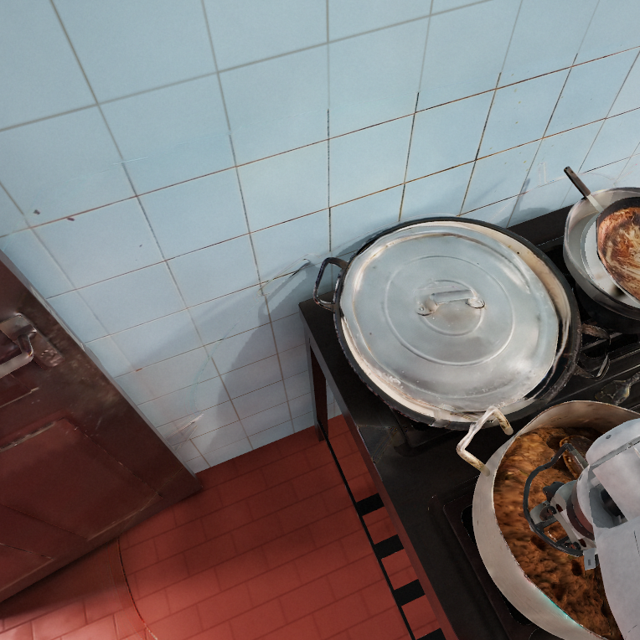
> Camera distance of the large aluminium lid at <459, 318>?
36.6 inches.
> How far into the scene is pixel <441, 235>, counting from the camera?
40.8 inches.
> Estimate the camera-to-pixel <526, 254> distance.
39.9 inches.
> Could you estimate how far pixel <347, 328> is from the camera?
36.4 inches.
